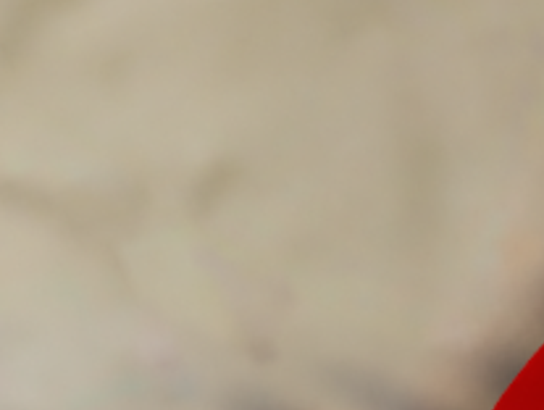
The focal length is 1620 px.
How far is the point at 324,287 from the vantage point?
10.3cm

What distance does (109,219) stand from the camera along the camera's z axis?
10.1 cm

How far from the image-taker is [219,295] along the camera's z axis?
103 millimetres

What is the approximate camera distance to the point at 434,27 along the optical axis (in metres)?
0.095

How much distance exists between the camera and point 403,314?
10.4cm

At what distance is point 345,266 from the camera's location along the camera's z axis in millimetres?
102

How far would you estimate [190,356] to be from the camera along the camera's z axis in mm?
105

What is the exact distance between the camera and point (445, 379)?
0.106 metres

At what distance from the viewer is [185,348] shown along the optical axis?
105 mm
